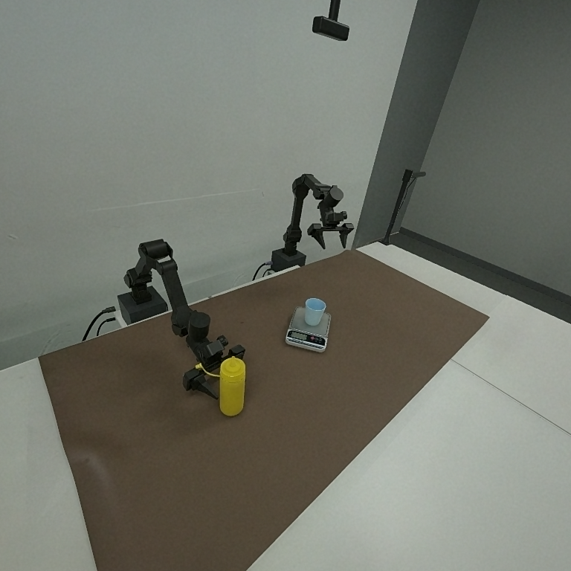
Operator: Please report the distance between the lens and pixel (98, 341). (Unit: centimetres) Reply in plain English.
Robot: The depth of pixel (98, 341) is 98.2 cm.
Operator: Estimate depth: the light blue cup @ (311, 304). (Unit: centimetres) Reply in plain English.
Robot: From where the picture was taken, the light blue cup @ (311, 304) is about 114.5 cm away.
Operator: How far back from the lens is the yellow seasoning bottle @ (227, 406) in centimetres? Reply in plain English.
Robot: The camera sees the yellow seasoning bottle @ (227, 406) at a depth of 79.1 cm.
Operator: From where this photo was taken, how far away is pixel (491, 321) in centimetres? Reply in plain English.
Robot: The distance from the camera to pixel (491, 321) comes out to 138.8 cm.
